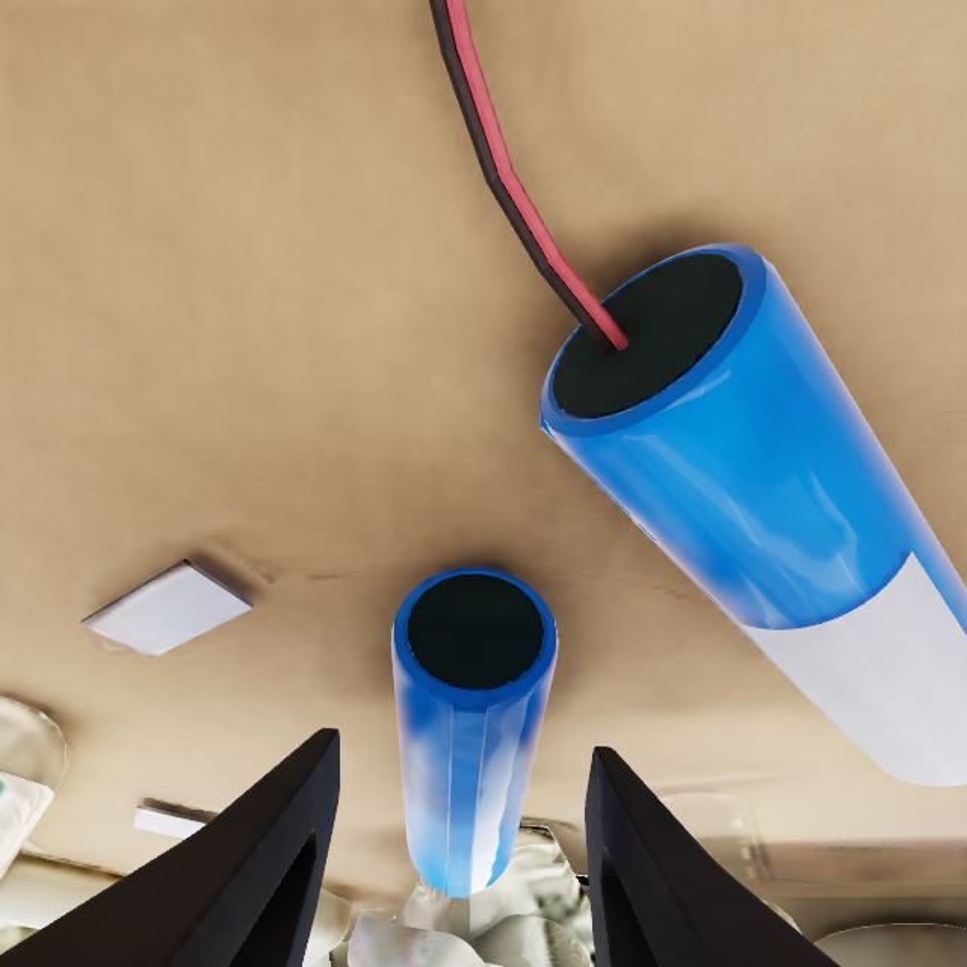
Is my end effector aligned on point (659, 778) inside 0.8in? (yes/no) No.
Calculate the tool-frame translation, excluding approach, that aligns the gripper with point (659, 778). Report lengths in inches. Right by 1.6in and down by 1.0in.
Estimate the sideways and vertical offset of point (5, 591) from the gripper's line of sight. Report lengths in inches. Left by 2.9in and up by 1.1in.
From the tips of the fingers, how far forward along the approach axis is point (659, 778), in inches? ~0.9in.
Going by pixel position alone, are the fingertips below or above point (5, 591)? Below.
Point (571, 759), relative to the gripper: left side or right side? Right.
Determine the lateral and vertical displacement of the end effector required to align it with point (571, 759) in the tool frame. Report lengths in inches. Right by 0.8in and down by 0.7in.
